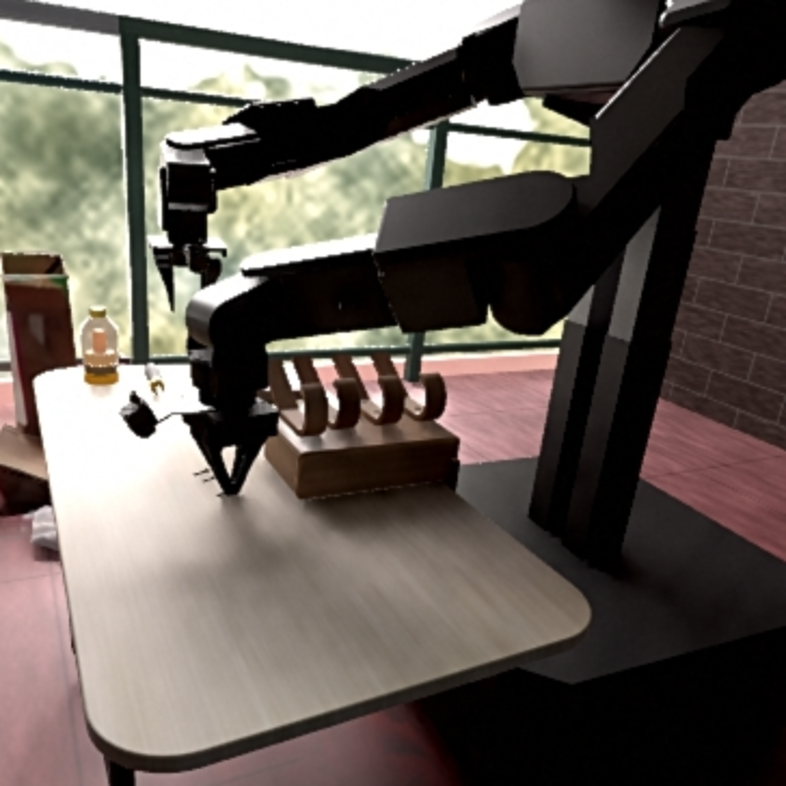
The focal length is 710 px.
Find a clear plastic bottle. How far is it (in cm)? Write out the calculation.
Pixel: (100, 329)
Endpoints: (99, 307), (99, 385)
Apparent size = 385 - 307 = 78 px
True size: about 11.2 cm
Distance = focal length * true size / apparent size = 710 * 11.2 / 78 = 101.9 cm
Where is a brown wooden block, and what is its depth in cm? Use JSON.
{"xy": [378, 437], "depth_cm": 78.7}
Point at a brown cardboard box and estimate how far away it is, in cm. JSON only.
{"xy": [37, 309], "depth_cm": 170.4}
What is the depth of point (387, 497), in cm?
77.5
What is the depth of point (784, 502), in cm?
201.6
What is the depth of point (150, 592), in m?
0.578
